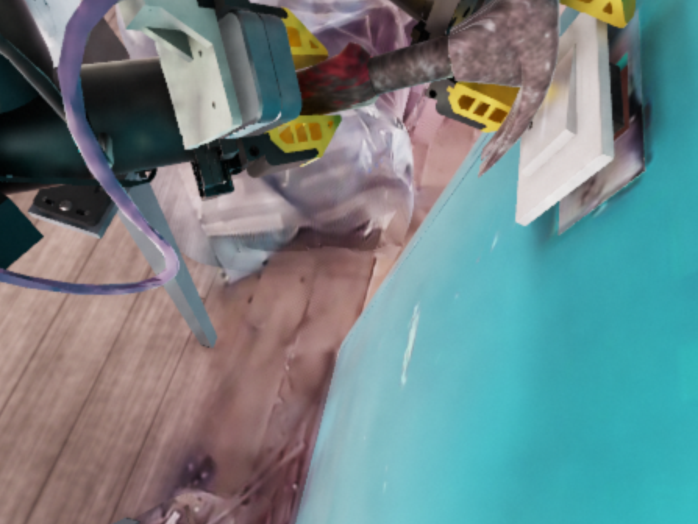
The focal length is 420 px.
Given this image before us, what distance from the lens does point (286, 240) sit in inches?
59.22

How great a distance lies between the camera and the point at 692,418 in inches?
5.33

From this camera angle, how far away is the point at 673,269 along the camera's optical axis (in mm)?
163

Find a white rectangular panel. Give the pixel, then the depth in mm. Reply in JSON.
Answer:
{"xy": [583, 69], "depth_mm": 230}

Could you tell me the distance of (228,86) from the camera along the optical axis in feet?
0.570

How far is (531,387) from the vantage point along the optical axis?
22.7 centimetres

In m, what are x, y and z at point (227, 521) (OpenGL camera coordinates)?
(-0.351, -0.745, -1.139)

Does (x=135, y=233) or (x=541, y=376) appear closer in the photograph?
(x=541, y=376)

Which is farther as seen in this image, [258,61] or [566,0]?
[566,0]

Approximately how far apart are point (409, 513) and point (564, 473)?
0.202 m

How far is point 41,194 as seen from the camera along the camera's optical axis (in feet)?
1.500

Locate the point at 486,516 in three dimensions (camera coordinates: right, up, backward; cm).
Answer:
(7.6, -14.3, -22.9)

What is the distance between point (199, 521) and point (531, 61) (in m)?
1.337

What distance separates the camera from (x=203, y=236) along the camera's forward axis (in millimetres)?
1449

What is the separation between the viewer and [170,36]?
0.174 meters

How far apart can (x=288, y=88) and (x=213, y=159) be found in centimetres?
7.3

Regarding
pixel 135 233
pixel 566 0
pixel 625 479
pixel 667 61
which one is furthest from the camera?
pixel 135 233

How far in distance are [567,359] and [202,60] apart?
8.36 inches
